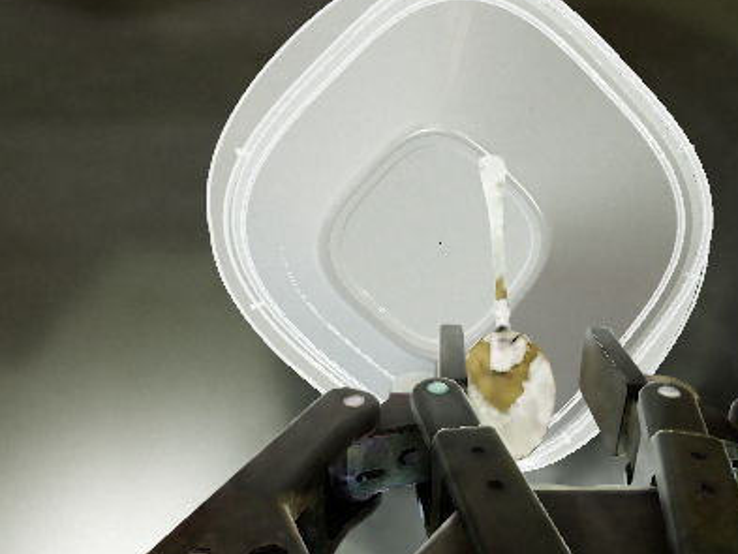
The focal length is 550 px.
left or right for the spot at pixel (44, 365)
left
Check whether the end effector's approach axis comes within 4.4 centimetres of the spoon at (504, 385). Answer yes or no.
yes
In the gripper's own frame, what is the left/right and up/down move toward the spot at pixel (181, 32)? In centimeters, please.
14.1 centimetres to the left, 10.0 centimetres up
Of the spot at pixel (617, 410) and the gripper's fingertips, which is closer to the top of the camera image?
the gripper's fingertips
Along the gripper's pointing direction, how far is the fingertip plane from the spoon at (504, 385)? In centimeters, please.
roughly 3.3 centimetres
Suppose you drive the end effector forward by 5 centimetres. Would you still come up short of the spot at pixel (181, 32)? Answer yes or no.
yes
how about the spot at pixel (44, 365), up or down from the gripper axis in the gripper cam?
down
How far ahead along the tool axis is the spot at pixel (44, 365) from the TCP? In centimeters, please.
roughly 6.3 centimetres
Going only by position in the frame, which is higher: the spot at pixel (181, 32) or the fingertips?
the spot at pixel (181, 32)
